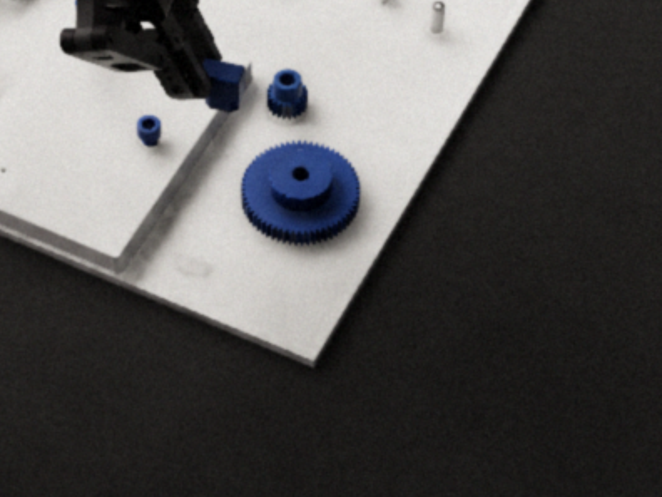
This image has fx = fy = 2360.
What depth does the camera see the small blue gear @ 286,97 at (feet)? Reply in plain English.
It's 4.2 feet away.
I'd like to know the distance between the small blue gear @ 286,97 and the spot at 166,352. Measure in feet. Reply in plain English.
The distance is about 0.5 feet.
I'd like to know the distance between the spot at 600,293 and the large blue gear @ 290,204. Measure in feet. Reply in plain English.
My estimate is 0.5 feet.
From this vantage point, how far off is the large blue gear @ 290,204 (feet)? Reply in plain English.
Around 4.0 feet.
distance from camera to the spot at 514,129 (feet)? Reply in plain English.
Somewhere near 4.2 feet.
Work out how far the spot at 600,293 is from the camera's viewpoint. Measure in feet. Reply in plain English.
Roughly 4.0 feet.
